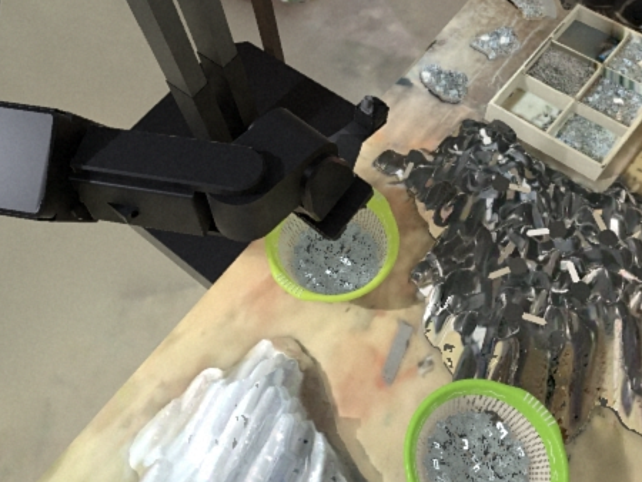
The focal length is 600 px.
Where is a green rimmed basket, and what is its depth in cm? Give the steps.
Location: (445, 392)
Opposite edges: (404, 467), (569, 467)
Span in pixels = 569 − 404 = 165 px
True span ≈ 15.7 cm
Depth = focal length × true span ÷ span in pixels = 600 × 15.7 ÷ 165 = 57.1 cm
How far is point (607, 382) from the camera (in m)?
0.654
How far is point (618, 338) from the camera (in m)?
0.649
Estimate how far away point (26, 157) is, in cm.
44.3
